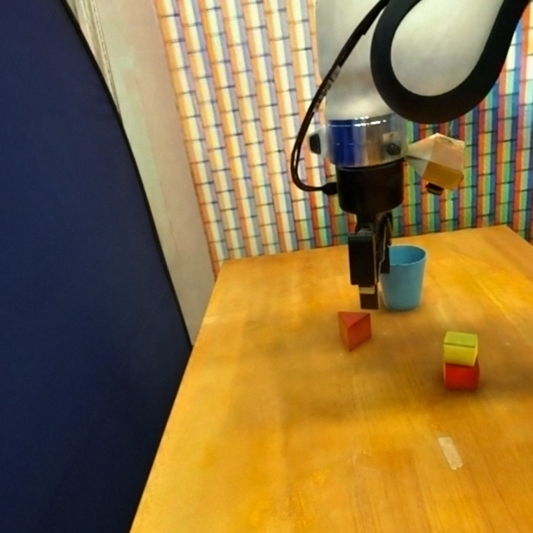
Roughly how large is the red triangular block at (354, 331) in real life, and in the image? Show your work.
Actual size ≈ 4.8 cm
Endpoints: (353, 312), (356, 347)
Size in the image = √((356 - 353)² + (347 - 312)²) = 35 px
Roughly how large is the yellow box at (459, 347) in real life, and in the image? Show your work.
Actual size ≈ 4.0 cm
Endpoints: (443, 346), (477, 350)
Size in the image = √((477 - 443)² + (350 - 346)²) = 34 px
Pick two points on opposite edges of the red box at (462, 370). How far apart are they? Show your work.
Actual size ≈ 4.0 cm
Endpoints: (443, 370), (479, 370)
Size in the image = 479 - 443 = 36 px
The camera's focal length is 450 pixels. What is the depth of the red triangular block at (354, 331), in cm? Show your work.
Depth = focal length × actual size / size in the image = 450 × 4.8 / 35 = 61.7 cm
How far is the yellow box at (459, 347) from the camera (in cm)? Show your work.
Depth = focal length × actual size / size in the image = 450 × 4.0 / 34 = 52.9 cm
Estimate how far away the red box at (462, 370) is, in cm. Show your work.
Depth = focal length × actual size / size in the image = 450 × 4.0 / 36 = 50.0 cm
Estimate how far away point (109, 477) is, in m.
0.69
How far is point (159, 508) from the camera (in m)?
0.43
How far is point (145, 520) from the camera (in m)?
0.42
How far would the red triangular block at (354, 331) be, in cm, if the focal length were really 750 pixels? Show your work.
Depth = focal length × actual size / size in the image = 750 × 4.8 / 35 = 102.9 cm
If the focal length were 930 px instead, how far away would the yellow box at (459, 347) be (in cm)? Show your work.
Depth = focal length × actual size / size in the image = 930 × 4.0 / 34 = 109.4 cm
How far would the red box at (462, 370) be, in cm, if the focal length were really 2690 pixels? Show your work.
Depth = focal length × actual size / size in the image = 2690 × 4.0 / 36 = 298.9 cm
